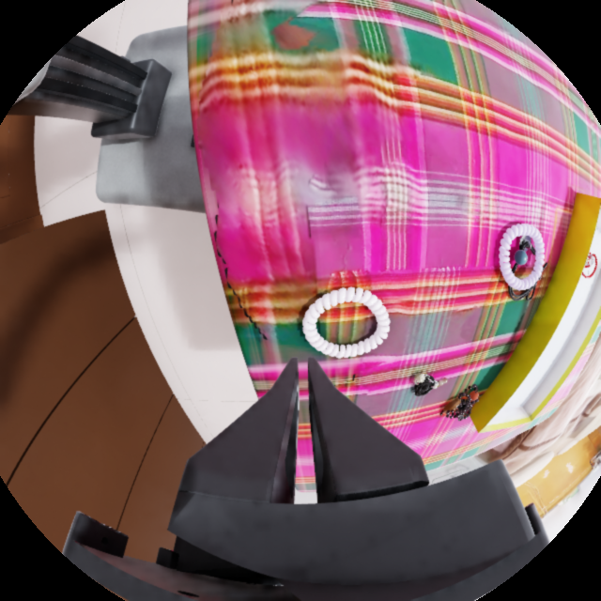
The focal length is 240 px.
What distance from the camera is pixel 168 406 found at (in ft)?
2.724

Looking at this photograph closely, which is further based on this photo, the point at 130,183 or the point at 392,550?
the point at 130,183

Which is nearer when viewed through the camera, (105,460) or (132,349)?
(105,460)

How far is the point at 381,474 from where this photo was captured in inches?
1.37

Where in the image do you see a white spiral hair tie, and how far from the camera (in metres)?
(377, 306), 0.147 metres

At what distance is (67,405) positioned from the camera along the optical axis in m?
0.353

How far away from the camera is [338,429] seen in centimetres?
5.1

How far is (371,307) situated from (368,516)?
129 mm

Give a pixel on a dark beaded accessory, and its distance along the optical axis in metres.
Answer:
[464, 408], 0.197 metres

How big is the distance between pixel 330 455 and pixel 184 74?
0.599 meters

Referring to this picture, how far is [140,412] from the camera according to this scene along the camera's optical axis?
25.45 inches

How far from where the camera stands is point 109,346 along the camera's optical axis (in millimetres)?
563

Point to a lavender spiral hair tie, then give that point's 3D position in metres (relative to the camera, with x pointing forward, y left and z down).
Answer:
(523, 230), at (0.118, -0.167, -0.052)

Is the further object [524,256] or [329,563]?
[524,256]

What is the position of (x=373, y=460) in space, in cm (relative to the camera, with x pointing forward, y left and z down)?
(3.9, -1.5, 3.2)

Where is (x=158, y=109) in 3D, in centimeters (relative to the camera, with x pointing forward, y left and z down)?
(30.9, 28.4, -38.1)

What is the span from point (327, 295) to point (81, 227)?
73.4 centimetres

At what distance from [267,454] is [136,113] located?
20.15 inches

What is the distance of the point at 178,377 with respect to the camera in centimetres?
89.5

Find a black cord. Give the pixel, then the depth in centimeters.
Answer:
(522, 255), 12.6 centimeters

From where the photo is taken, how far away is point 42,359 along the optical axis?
0.309 meters
